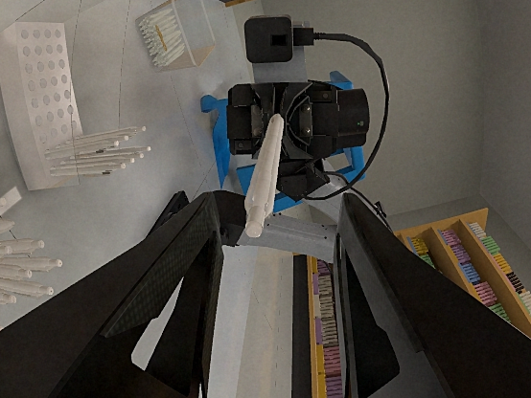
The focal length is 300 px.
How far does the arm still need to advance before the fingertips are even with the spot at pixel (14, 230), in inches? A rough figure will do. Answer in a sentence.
Moving straight along its axis, the tool tip reaches the level of the spot at pixel (14, 230) after 2 in.

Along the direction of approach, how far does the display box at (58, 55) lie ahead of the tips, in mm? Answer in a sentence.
Moving straight along its axis, the tool tip reaches the level of the display box at (58, 55) after 133 mm.

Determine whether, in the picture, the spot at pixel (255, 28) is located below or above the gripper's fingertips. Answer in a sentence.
The spot at pixel (255, 28) appears above the gripper's fingertips in the picture.

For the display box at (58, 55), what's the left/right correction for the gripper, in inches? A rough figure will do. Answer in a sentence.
The sideways correction needed to align the end effector with the display box at (58, 55) is 7 in to the left.

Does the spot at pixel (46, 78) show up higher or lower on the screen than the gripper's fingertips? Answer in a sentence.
The spot at pixel (46, 78) is higher in the shot.

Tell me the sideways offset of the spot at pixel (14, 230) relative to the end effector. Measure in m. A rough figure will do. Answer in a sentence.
To line the gripper up with the spot at pixel (14, 230), it needs to move 0.27 m to the left.

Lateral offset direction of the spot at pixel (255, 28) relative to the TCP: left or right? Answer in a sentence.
With respect to the fingers, the spot at pixel (255, 28) is located on the left.

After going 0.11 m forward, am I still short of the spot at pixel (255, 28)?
yes

